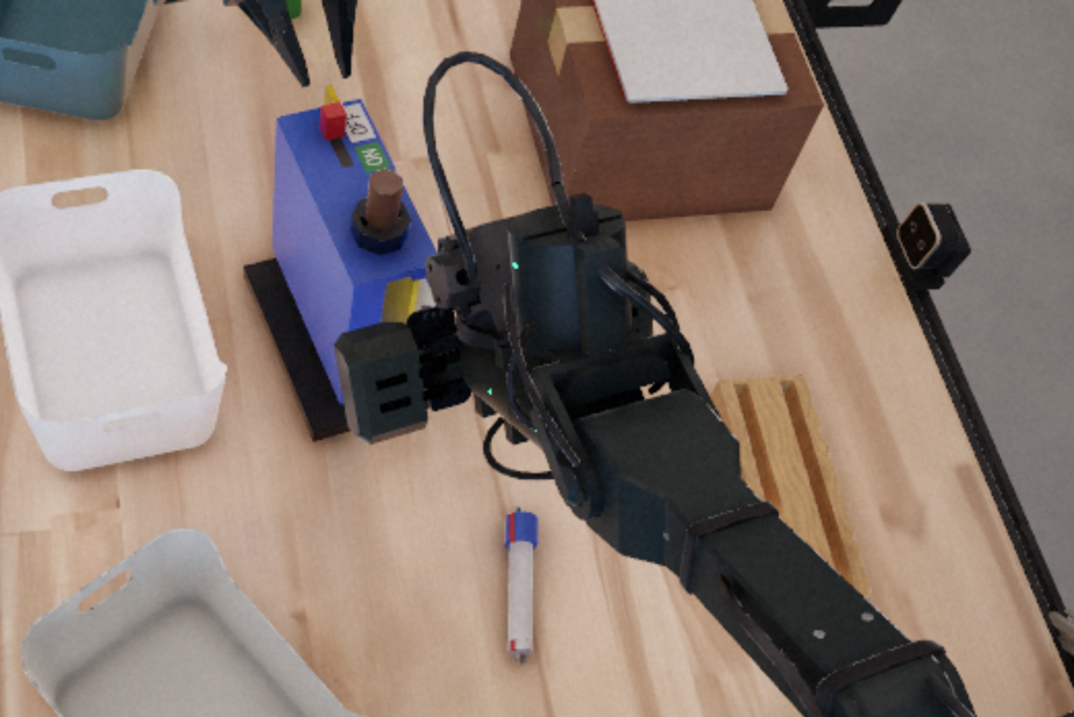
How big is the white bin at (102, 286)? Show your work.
Actual span ≈ 20.1 cm
Edge pixels: (80, 178), (136, 458)
Span in the image = √((136 - 80)² + (458 - 178)²) = 286 px
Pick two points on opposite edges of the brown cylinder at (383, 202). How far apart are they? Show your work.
Actual span ≈ 3.7 cm
Edge pixels: (380, 229), (387, 169)
Span in the image = √((387 - 380)² + (229 - 169)²) = 60 px
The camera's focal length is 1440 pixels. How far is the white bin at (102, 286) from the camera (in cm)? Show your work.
Depth = focal length × actual span / span in the image = 1440 × 20.1 / 286 = 101.2 cm
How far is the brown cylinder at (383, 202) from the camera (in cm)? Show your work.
Depth = focal length × actual span / span in the image = 1440 × 3.7 / 60 = 88.8 cm
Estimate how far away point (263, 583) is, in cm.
95.0
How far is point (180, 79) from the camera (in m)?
1.159
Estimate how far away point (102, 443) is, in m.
0.936
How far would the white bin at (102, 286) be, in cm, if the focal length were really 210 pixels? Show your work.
Depth = focal length × actual span / span in the image = 210 × 20.1 / 286 = 14.8 cm
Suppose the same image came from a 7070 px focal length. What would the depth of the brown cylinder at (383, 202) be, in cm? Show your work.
Depth = focal length × actual span / span in the image = 7070 × 3.7 / 60 = 436.0 cm
